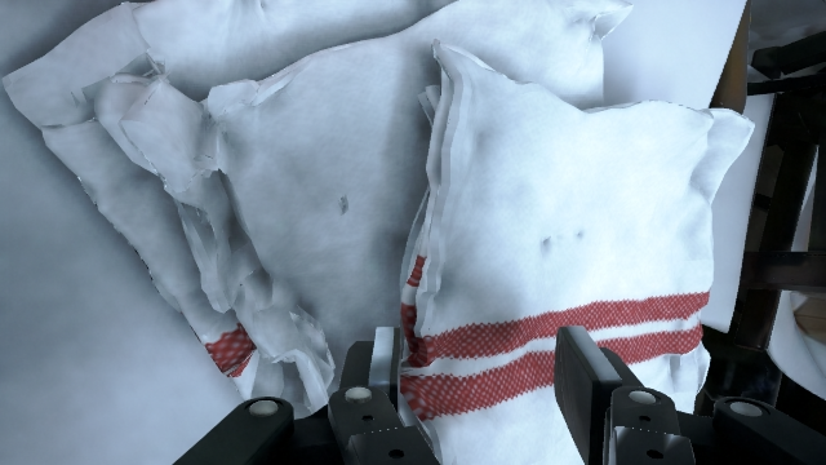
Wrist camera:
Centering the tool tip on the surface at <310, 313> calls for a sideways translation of 1.9 in to the left.
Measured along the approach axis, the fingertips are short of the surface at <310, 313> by 0.7 in.
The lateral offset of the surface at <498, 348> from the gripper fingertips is 0.3 in to the right.
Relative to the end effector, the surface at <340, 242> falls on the left.
